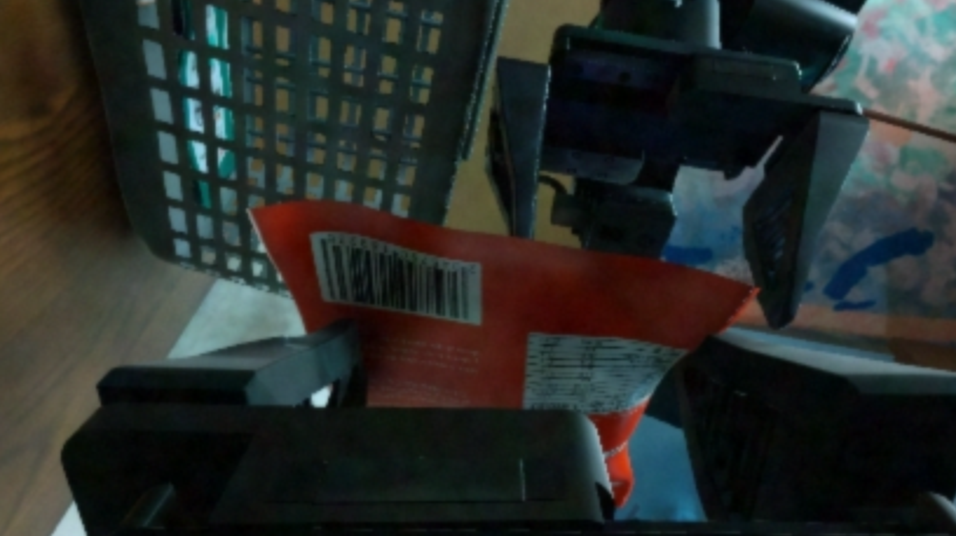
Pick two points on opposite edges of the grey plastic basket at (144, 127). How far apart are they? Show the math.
Actual size: about 28.0 cm
Edges: (86, 36), (489, 76)
Apparent size = sqrt((489 - 86)^2 + (76 - 36)^2) = 405 px
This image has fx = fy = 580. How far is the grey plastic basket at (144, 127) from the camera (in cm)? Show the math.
Depth = focal length * actual size / apparent size = 580 * 28.0 / 405 = 40.1 cm
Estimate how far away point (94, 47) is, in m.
0.41
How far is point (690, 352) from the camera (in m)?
0.14
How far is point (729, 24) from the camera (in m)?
0.29
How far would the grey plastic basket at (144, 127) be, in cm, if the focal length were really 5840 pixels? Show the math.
Depth = focal length * actual size / apparent size = 5840 * 28.0 / 405 = 403.8 cm
